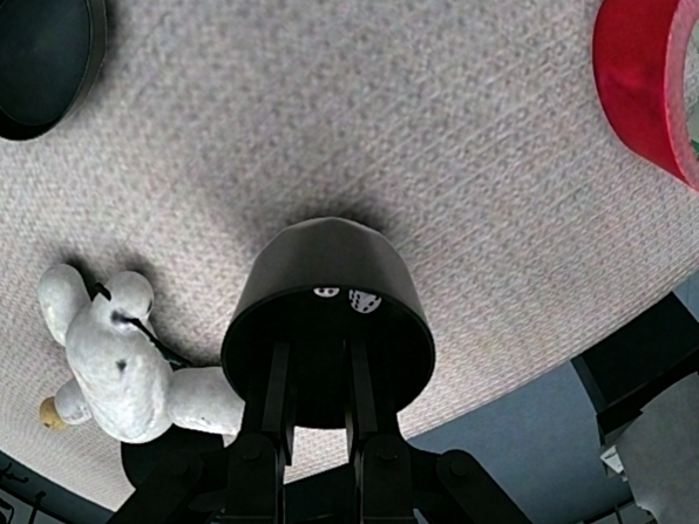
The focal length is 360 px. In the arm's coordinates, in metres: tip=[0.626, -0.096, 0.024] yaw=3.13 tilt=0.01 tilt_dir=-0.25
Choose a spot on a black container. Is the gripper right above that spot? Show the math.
Black container: at (27, 75)
Spot straight below the gripper: (322, 284)
Gap right in the image: about -0.130 m
Gap up in the image: about 0.112 m
Image right, in the arm's axes = (cos(yaw), sin(yaw)) = (cos(3.13), sin(3.13)) = (-1.000, 0.012)
Image up, in the arm's axes = (-sin(yaw), cos(yaw)) = (-0.012, -1.000)
Move = gap right * image right + gap up * image up = -0.130 * (-1.000, 0.012) + 0.112 * (-0.012, -1.000) = (0.129, -0.114) m
New position = tip + move = (0.626, -0.096) + (0.129, -0.114) = (0.755, -0.210) m
Distance to move = sqrt(0.129^2 + (-0.114)^2) = 0.172 m
Lined up (within 0.02 m)? 0.172 >= 0.02, so no
